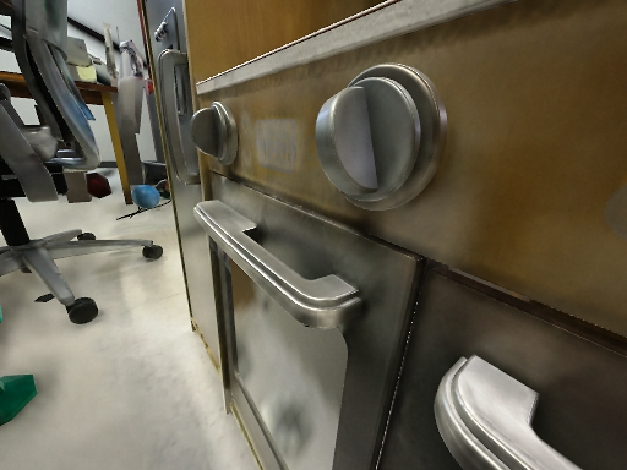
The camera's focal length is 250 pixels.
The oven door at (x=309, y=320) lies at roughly 129 millimeters from the camera.
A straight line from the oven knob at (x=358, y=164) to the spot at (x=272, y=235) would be 131 millimeters long.
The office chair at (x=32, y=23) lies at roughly 556 millimeters from the camera.
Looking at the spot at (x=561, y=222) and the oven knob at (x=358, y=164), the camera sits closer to the spot at (x=561, y=222).
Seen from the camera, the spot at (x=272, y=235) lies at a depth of 214 millimeters.
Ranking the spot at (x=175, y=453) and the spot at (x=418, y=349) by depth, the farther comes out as the spot at (x=175, y=453).
